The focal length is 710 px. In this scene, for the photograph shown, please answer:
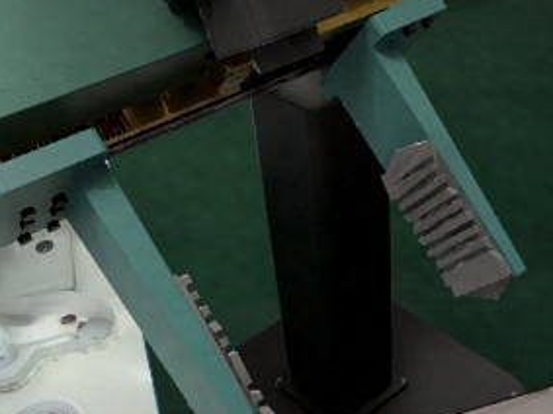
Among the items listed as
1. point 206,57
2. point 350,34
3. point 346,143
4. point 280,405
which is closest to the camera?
point 206,57

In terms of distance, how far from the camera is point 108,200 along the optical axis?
0.16m

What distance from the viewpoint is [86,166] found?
160 mm

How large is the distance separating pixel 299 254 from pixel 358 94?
0.83 metres

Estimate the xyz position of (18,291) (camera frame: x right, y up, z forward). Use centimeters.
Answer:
(-36.5, -12.0, 97.8)

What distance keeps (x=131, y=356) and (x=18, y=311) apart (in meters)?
0.18

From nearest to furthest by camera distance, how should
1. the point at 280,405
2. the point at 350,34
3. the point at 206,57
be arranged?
the point at 206,57, the point at 350,34, the point at 280,405

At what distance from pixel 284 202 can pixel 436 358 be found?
50.6cm

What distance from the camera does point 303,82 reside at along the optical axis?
873 millimetres

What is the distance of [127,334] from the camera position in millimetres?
914

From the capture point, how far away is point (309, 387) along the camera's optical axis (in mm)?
1223

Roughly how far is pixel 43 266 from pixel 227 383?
3.045 feet

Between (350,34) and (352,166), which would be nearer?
(350,34)

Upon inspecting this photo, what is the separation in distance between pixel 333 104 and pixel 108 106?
0.73 meters

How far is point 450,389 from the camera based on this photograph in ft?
4.10

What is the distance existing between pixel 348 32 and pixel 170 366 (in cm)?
11.7

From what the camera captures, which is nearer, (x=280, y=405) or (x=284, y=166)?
(x=284, y=166)

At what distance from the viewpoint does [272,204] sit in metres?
1.04

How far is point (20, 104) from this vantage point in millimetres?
151

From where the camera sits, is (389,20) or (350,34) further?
(350,34)

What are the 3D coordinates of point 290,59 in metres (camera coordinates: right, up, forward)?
(0.003, 0.032, 0.159)

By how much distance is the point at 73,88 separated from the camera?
157 mm

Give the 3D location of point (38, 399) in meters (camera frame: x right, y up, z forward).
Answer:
(-0.291, -0.234, 0.834)
